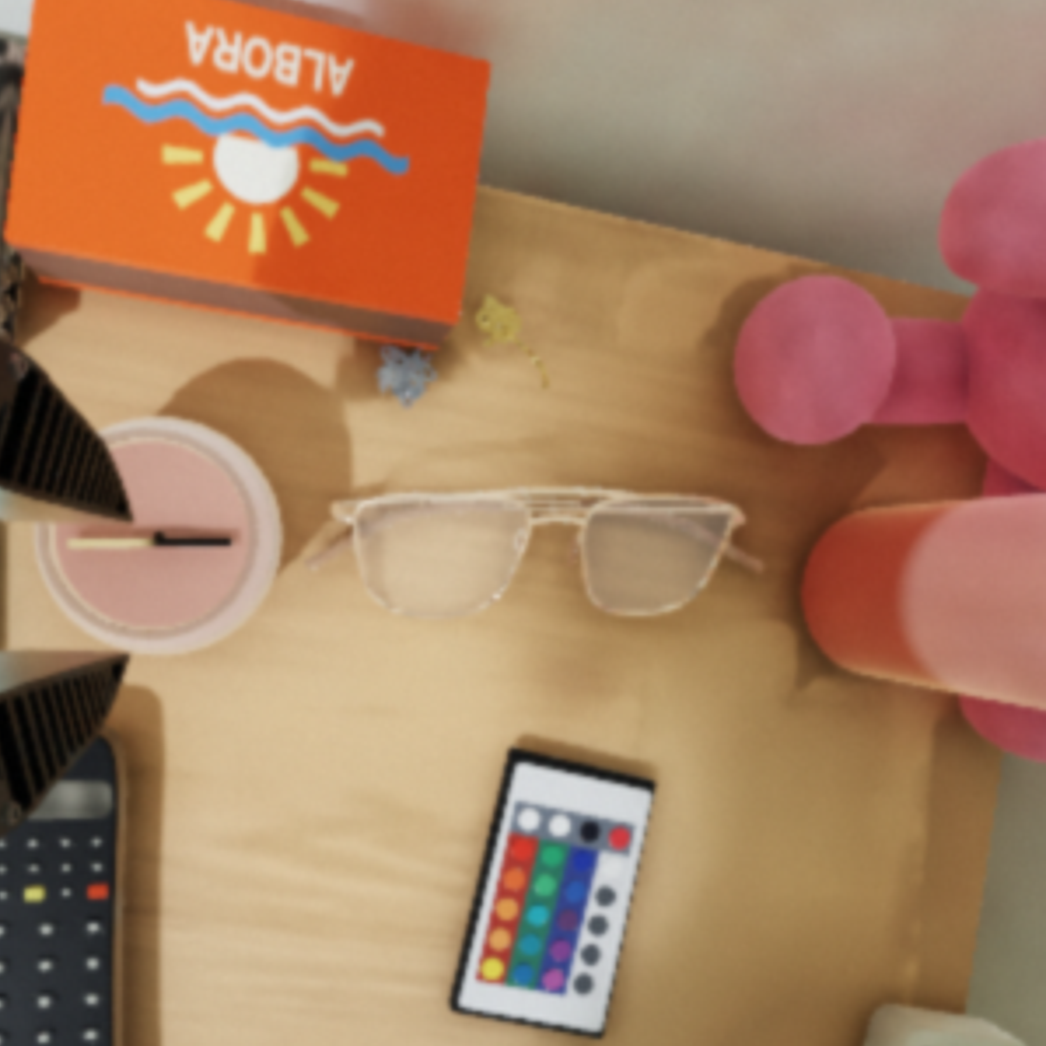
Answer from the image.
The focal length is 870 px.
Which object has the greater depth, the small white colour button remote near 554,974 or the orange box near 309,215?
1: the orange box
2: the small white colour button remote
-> 2: the small white colour button remote
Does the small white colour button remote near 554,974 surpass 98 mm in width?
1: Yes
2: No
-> 2: No
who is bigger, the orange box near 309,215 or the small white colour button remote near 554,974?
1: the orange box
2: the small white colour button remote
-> 1: the orange box
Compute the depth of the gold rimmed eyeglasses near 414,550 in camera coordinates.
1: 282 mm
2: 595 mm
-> 1: 282 mm
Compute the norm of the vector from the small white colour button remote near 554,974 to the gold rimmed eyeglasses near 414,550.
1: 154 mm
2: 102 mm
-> 1: 154 mm
